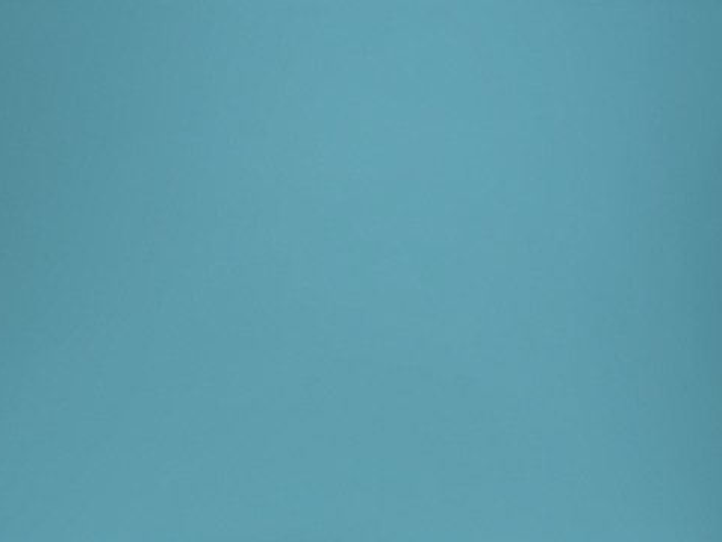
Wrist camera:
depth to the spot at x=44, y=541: 0.11 meters
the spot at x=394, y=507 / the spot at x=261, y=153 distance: 0.05 meters
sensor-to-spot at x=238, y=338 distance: 0.11 meters
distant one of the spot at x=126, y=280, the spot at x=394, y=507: the spot at x=394, y=507
